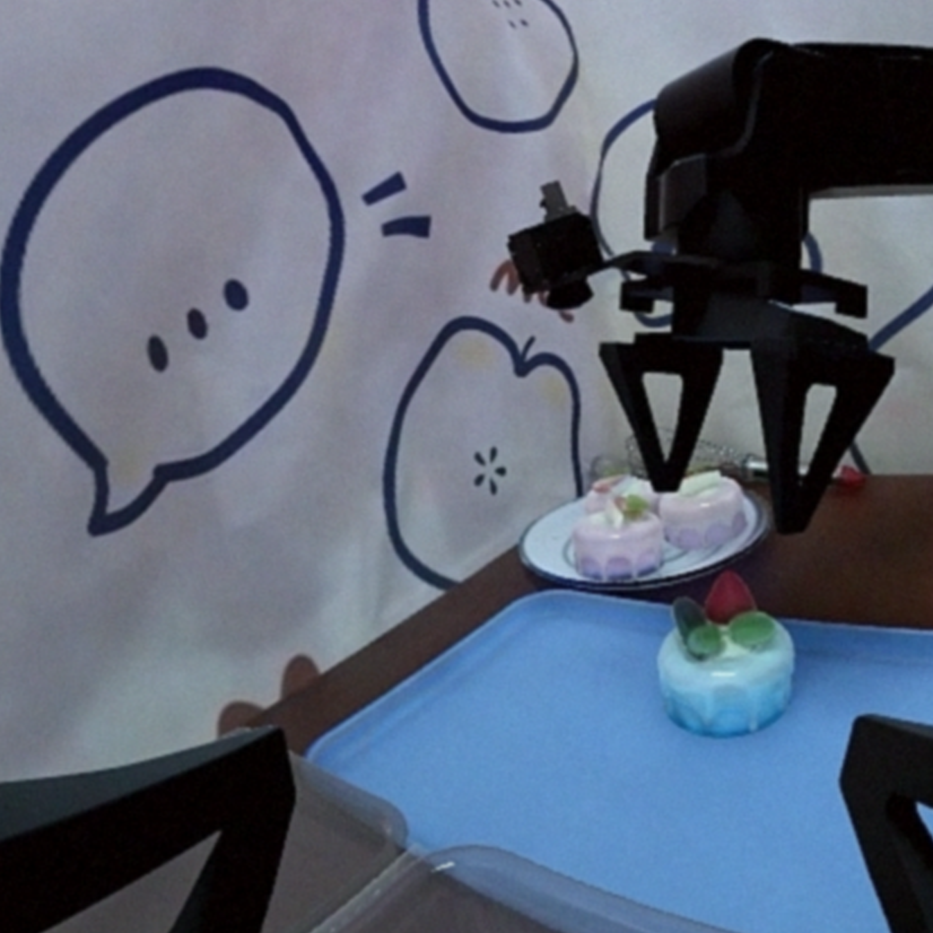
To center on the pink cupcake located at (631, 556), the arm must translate right.
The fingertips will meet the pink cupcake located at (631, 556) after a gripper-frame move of 2.5 inches right, 3.2 inches down and 13.3 inches forward.
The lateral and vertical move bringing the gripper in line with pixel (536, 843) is 0.1 inches left and 5.3 inches down.
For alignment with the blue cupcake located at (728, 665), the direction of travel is right.
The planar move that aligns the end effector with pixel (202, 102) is 7.2 inches left and 7.9 inches up.
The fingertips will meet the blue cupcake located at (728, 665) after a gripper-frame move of 3.3 inches right, 3.1 inches down and 6.8 inches forward.
